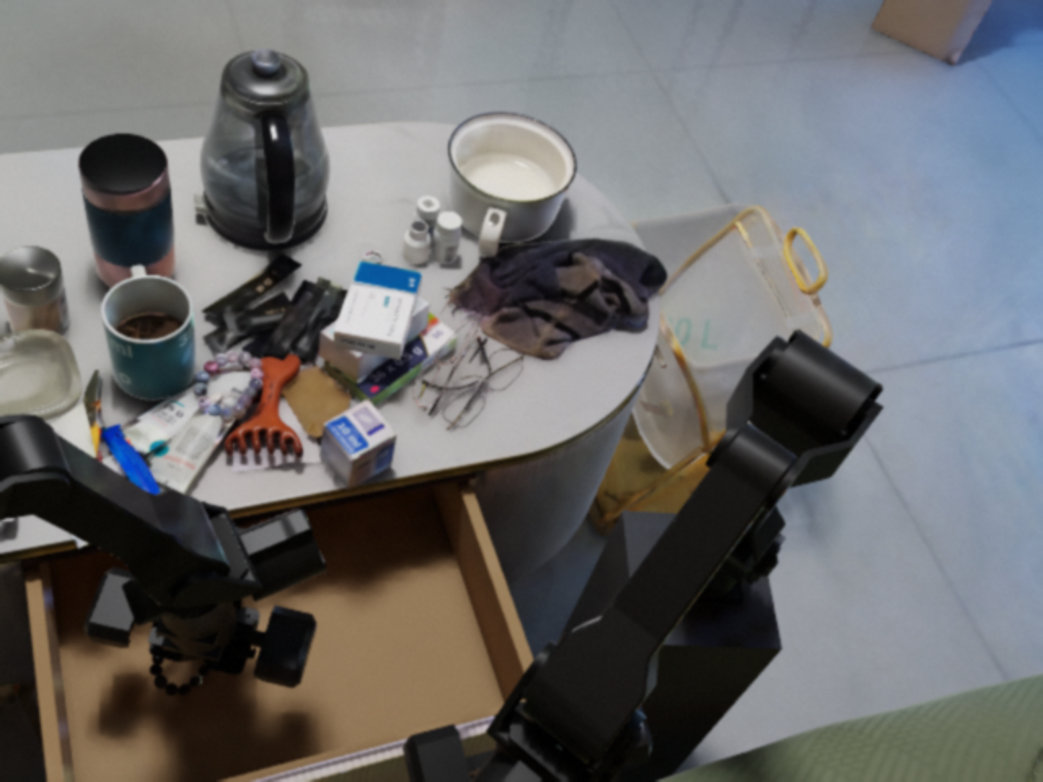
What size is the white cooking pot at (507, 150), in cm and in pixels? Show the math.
True size ≈ 15.7 cm
Edge pixels: (479, 114), (539, 234)
Size in the image = √((539 - 479)² + (234 - 114)²) = 134 px
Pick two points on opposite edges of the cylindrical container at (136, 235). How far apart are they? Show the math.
True size ≈ 8.0 cm
Edge pixels: (89, 239), (174, 232)
Size in the image = √((174 - 89)² + (239 - 232)²) = 85 px
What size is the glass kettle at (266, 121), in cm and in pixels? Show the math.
True size ≈ 21.7 cm
Edge pixels: (257, 250), (272, 50)
Size in the image = √((272 - 257)² + (250 - 50)²) = 201 px
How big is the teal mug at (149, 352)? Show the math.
True size ≈ 11.9 cm
Edge pixels: (145, 273), (152, 398)
Size in the image = √((152 - 145)² + (398 - 273)²) = 125 px
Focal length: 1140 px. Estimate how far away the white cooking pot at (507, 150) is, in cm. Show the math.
Depth = focal length × true size / size in the image = 1140 × 15.7 / 134 = 133.6 cm
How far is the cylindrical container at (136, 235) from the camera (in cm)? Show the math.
Depth = focal length × true size / size in the image = 1140 × 8.0 / 85 = 107.3 cm
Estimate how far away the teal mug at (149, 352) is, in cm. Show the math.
Depth = focal length × true size / size in the image = 1140 × 11.9 / 125 = 108.5 cm
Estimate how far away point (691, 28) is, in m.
2.437
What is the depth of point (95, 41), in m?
2.076
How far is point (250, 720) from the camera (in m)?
1.069
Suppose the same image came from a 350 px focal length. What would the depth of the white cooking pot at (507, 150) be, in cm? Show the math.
Depth = focal length × true size / size in the image = 350 × 15.7 / 134 = 41.0 cm
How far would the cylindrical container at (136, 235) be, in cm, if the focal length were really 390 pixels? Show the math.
Depth = focal length × true size / size in the image = 390 × 8.0 / 85 = 36.7 cm
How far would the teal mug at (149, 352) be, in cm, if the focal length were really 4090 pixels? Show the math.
Depth = focal length × true size / size in the image = 4090 × 11.9 / 125 = 389.4 cm
